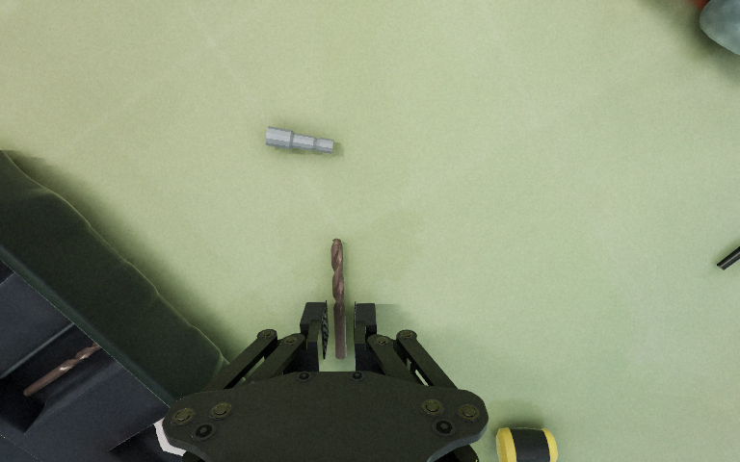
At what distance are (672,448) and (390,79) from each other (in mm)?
241

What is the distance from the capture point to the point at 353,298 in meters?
0.201

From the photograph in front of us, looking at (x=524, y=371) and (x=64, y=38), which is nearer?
(x=64, y=38)

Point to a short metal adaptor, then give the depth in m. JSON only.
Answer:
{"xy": [326, 144], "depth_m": 0.168}

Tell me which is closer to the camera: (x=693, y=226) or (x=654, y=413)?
(x=693, y=226)

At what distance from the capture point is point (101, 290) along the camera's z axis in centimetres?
16.3

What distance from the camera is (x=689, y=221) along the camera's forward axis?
18.7 cm

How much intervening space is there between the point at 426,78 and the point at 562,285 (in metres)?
0.109

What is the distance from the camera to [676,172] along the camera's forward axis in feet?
0.587

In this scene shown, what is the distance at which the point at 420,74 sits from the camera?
0.541ft

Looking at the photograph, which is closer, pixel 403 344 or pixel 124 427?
pixel 403 344

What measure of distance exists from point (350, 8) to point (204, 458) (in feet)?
0.485

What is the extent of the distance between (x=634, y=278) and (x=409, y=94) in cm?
13.0

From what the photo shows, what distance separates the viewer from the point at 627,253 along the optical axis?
7.58 inches

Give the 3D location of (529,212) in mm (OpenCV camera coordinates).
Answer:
(67, -8, 185)

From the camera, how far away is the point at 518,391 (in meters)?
0.221

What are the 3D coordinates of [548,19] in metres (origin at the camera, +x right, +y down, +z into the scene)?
(0.064, -0.075, 0.158)

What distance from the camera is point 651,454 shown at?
238 millimetres
